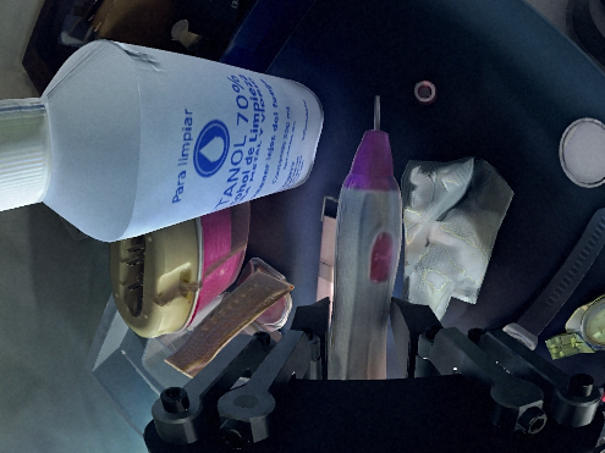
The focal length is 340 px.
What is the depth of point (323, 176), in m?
0.231
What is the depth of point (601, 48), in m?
0.374
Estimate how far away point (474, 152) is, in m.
0.202
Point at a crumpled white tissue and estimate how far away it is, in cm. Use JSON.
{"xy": [439, 268], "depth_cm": 20.2}
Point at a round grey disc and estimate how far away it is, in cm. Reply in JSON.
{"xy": [592, 139], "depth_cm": 17.8}
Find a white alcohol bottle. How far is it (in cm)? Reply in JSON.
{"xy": [158, 128], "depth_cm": 8.9}
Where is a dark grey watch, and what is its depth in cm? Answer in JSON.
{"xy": [565, 279], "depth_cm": 19.0}
